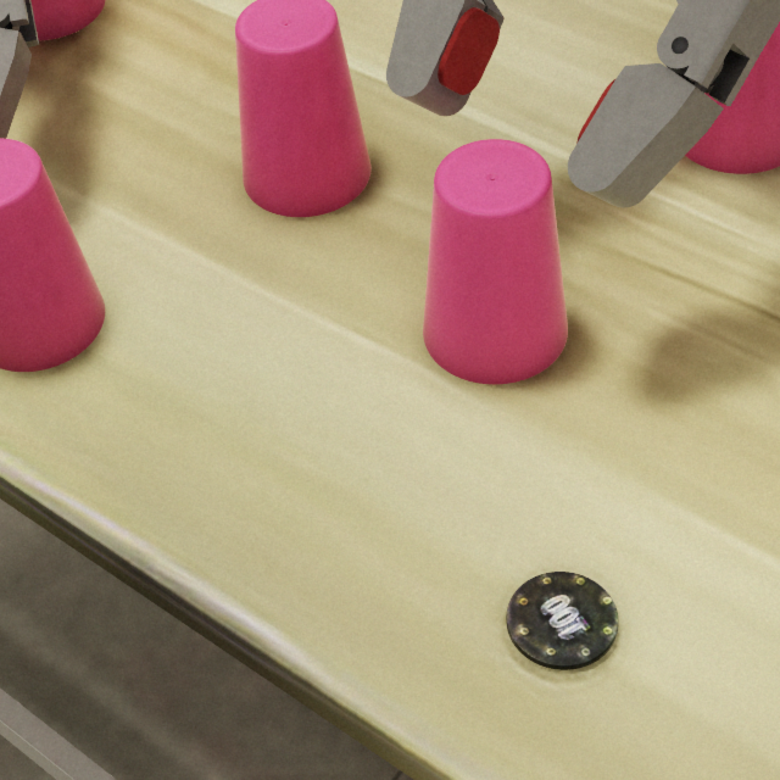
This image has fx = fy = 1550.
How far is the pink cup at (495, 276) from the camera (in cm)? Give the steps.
Real span ≈ 9.8 cm
Edge pixels: (495, 138), (495, 384)
Span in the image = 384 − 138 = 246 px
Depth = focal length × real span / span in the image = 1550 × 9.8 / 246 = 61.7 cm
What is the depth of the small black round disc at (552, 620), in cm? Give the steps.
Real span ≈ 3.9 cm
Edge pixels: (506, 620), (618, 620)
Span in the image = 618 − 506 = 112 px
Depth = focal length × real span / span in the image = 1550 × 3.9 / 112 = 54.0 cm
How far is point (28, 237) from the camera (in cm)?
60.7
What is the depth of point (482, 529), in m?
0.577
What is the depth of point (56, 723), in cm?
138.4
